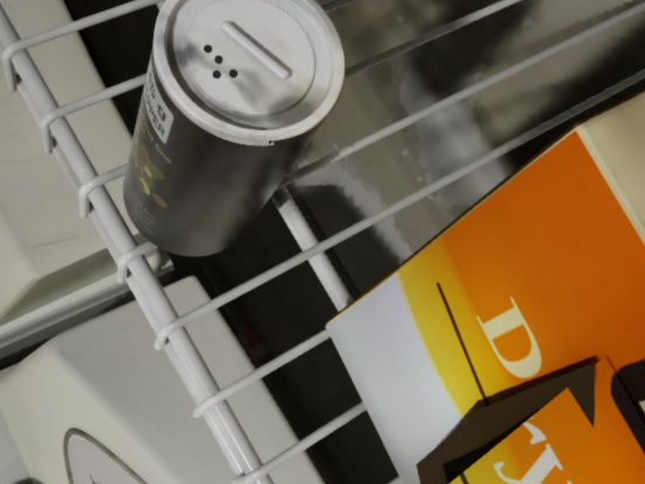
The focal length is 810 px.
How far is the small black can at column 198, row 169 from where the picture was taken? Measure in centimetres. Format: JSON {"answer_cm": 18.5}
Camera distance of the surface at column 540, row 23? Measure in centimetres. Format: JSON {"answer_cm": 51.1}
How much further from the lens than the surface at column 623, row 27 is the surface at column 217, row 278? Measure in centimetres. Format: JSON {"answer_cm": 87.1}
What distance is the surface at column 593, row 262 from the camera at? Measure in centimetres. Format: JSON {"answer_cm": 14.4}
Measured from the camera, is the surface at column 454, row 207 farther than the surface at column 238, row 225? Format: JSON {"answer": true}
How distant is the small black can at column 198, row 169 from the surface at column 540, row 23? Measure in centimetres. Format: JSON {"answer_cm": 38.4}
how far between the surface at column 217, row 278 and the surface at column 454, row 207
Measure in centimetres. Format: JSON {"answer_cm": 72.1}
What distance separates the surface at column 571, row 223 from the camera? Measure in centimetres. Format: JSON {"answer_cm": 14.5}
